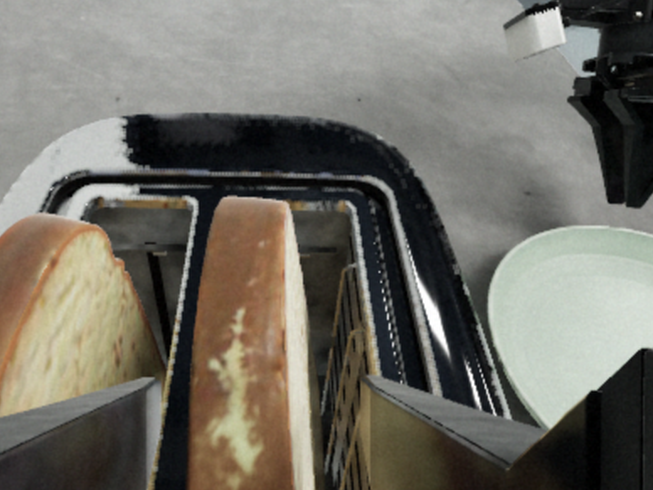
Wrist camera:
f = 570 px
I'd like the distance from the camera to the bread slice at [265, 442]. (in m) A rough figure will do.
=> Its depth is about 0.10 meters.
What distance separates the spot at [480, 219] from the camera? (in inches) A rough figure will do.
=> It's about 18 inches away.
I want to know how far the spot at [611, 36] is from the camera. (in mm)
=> I'd say 383 millimeters.
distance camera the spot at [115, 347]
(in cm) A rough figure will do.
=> I'd say 16 centimeters.
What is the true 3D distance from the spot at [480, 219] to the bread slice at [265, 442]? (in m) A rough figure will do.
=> Estimated: 0.38 meters.
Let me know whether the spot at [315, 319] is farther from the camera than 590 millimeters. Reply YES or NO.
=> NO
